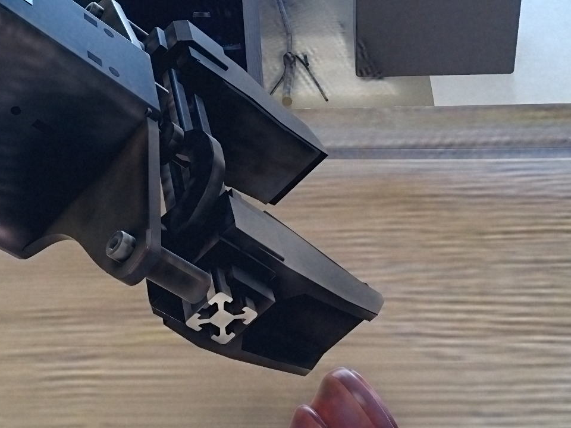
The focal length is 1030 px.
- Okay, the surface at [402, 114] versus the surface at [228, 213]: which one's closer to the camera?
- The surface at [228, 213]
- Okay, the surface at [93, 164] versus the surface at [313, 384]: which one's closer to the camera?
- The surface at [93, 164]
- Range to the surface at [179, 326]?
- ~20.5 cm
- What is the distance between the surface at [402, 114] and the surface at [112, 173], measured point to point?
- ~28.4 cm
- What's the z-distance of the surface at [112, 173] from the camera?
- ~20.6 cm
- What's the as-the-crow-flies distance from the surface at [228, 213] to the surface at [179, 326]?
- ~2.7 cm
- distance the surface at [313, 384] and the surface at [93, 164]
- ~16.0 cm
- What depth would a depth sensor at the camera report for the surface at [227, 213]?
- ~19.5 cm
